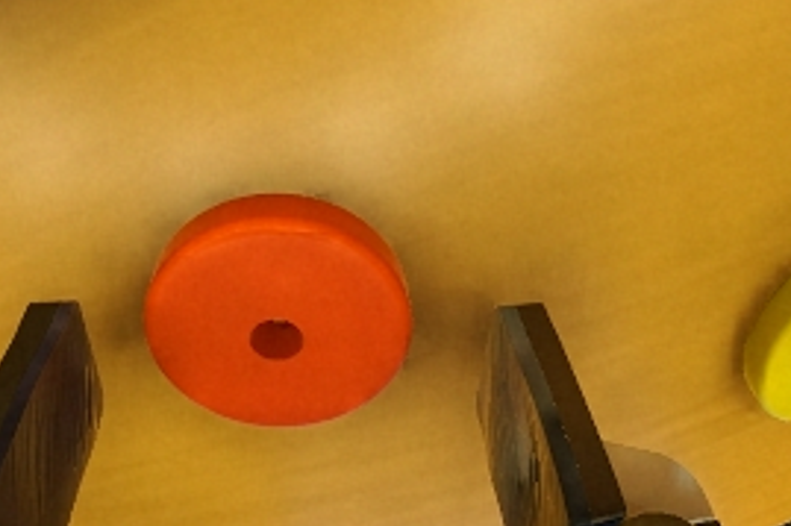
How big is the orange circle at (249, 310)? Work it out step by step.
Real size ≈ 3.6 cm
Opposite edges: (144, 310), (410, 310)
Size in the image = 410 - 144 = 266 px
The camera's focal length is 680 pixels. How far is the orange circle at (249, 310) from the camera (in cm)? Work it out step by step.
Distance from the camera = focal length * real size / size in the image = 680 * 3.6 / 266 = 9.2 cm
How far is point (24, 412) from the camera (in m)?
0.072
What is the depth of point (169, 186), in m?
0.091
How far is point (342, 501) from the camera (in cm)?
12.9
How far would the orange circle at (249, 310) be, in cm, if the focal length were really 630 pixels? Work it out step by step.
Distance from the camera = focal length * real size / size in the image = 630 * 3.6 / 266 = 8.5 cm
